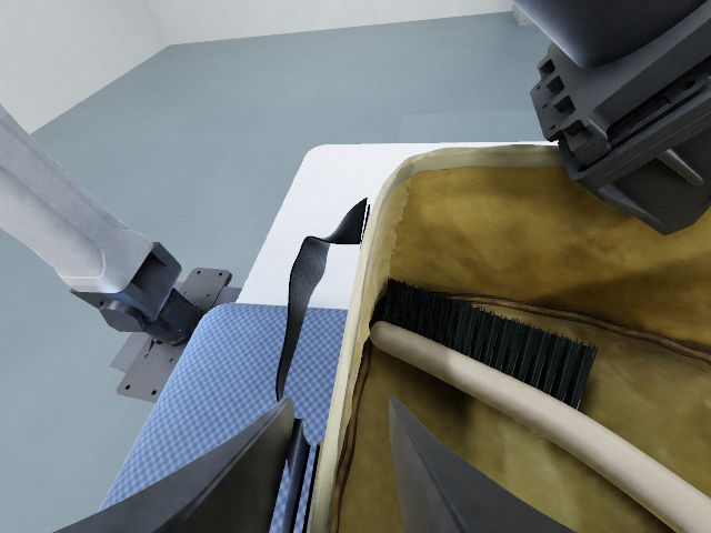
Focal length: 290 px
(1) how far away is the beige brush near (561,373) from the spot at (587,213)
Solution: 0.098 metres.
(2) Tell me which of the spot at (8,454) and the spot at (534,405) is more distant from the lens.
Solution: The spot at (8,454).
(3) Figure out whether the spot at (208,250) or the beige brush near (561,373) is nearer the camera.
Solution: The beige brush near (561,373).
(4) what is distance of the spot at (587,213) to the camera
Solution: 0.176 metres.
